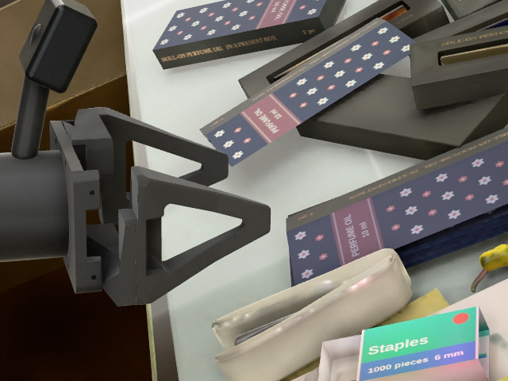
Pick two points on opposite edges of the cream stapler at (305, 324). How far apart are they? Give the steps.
Physical size ≈ 12.4 cm
Opposite edges: (216, 363), (410, 280)
Apparent size = √((410 − 216)² + (363 − 280)²) = 211 px
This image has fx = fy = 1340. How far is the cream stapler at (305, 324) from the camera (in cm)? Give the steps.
Depth = focal length × physical size / apparent size = 1340 × 12.4 / 211 = 78.7 cm
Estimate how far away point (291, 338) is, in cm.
77.9
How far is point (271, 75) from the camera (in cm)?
104.9
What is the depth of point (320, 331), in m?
0.78
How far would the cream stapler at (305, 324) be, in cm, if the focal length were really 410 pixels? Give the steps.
Depth = focal length × physical size / apparent size = 410 × 12.4 / 211 = 24.1 cm
